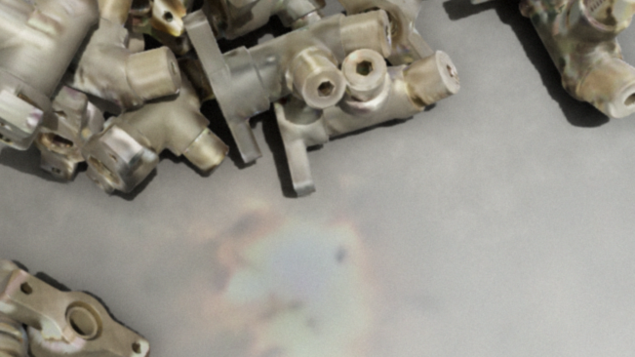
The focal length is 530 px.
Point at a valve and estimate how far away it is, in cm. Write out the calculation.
Position in the image: (302, 124)
Edge pixels: (285, 153), (419, 59)
Apparent size = √((419 - 285)² + (153 - 59)²) = 164 px
Actual size ≈ 3.7 cm
Depth = focal length · actual size / apparent size = 530 · 3.7 / 164 = 12.0 cm
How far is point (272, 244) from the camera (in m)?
0.128
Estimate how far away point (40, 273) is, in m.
0.137
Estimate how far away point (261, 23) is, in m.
0.128
